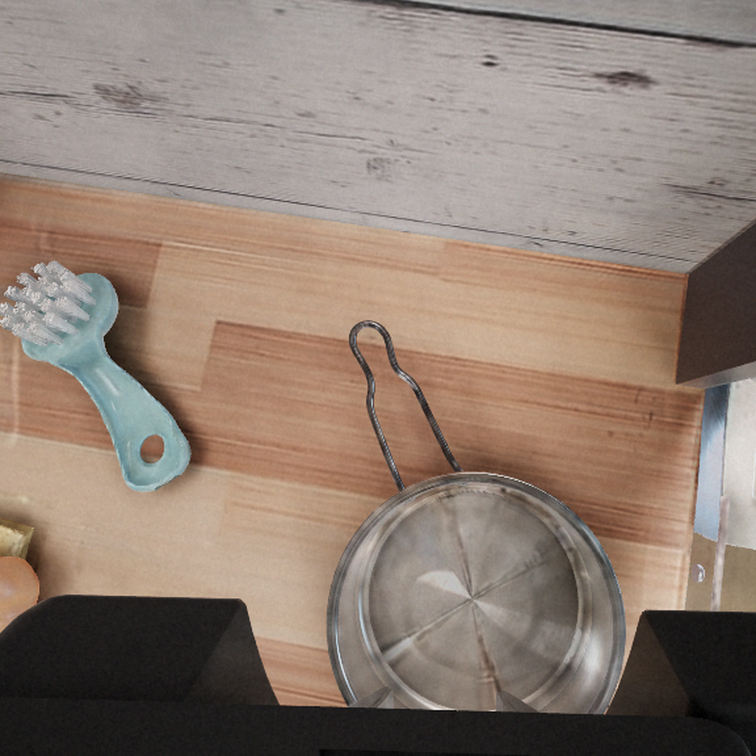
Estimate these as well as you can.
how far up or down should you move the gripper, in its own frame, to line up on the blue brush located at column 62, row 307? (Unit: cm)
8.8 centimeters up

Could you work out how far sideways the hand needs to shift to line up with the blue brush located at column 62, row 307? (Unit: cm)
14.1 centimeters left

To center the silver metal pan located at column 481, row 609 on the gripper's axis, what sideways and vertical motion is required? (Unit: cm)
1.3 centimeters right, 2.1 centimeters down

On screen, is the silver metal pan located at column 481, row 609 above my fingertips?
yes

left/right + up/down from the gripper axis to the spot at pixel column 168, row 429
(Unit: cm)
11.1 centimeters left, 3.8 centimeters up

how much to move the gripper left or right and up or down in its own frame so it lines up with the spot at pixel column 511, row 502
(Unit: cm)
2.4 centimeters right, 1.5 centimeters up

